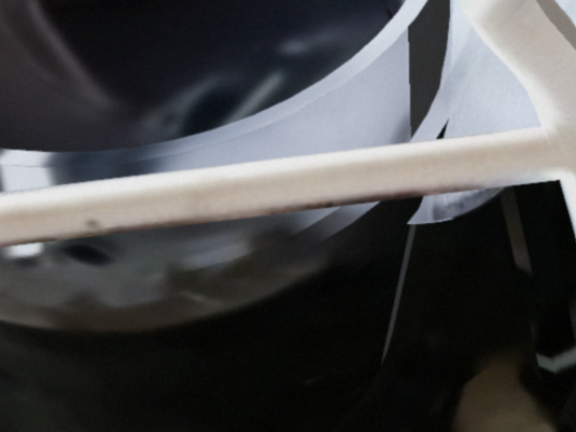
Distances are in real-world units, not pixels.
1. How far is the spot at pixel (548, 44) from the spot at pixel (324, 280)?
Approximately 0.238 metres.
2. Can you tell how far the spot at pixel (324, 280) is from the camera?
Approximately 0.802 metres.
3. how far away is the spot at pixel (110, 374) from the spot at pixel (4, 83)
Approximately 0.152 metres.
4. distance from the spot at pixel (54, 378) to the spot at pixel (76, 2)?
Approximately 0.191 metres.
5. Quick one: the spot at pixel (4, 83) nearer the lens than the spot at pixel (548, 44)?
No.
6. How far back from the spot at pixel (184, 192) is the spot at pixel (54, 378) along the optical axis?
Approximately 0.202 metres.
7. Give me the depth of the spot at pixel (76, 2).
Approximately 0.919 metres.
